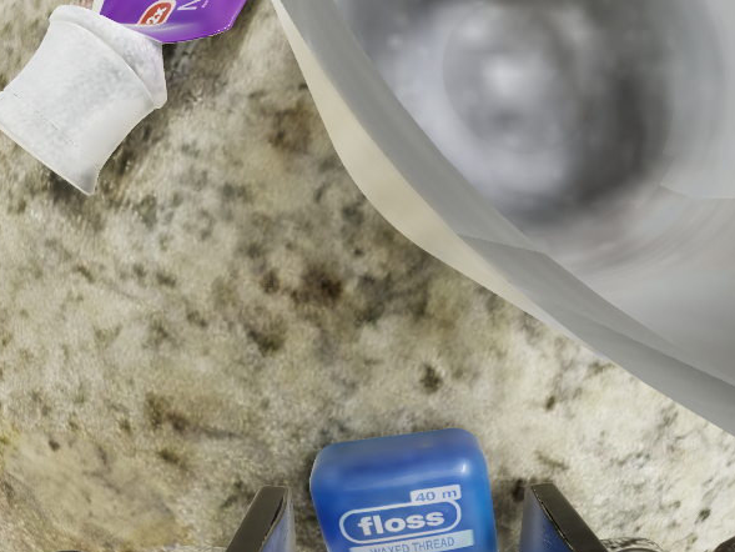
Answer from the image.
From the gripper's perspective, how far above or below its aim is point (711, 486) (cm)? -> Offset is 1.0 cm down.
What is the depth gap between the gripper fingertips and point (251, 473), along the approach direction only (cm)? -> Point (251, 473) is 0.6 cm ahead.
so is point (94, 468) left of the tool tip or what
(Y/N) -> Y
